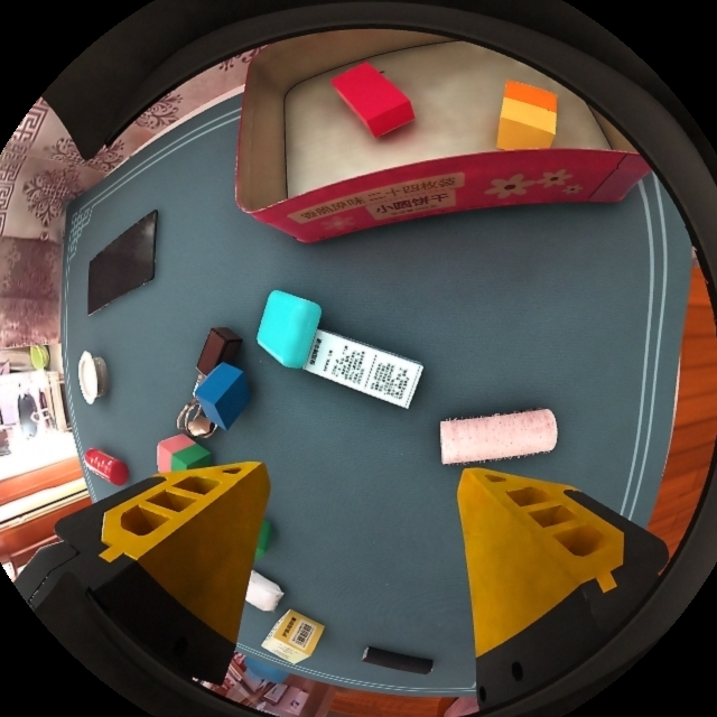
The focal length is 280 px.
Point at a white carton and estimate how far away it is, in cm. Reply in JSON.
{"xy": [369, 364], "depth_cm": 15.8}
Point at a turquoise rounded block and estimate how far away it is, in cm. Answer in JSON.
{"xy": [287, 341], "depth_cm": 15.3}
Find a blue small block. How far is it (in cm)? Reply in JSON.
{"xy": [216, 397], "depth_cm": 16.5}
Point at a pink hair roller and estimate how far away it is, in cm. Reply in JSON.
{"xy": [510, 427], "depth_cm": 14.1}
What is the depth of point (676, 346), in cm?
11.7
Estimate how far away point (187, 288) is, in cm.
21.5
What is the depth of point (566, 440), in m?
0.153
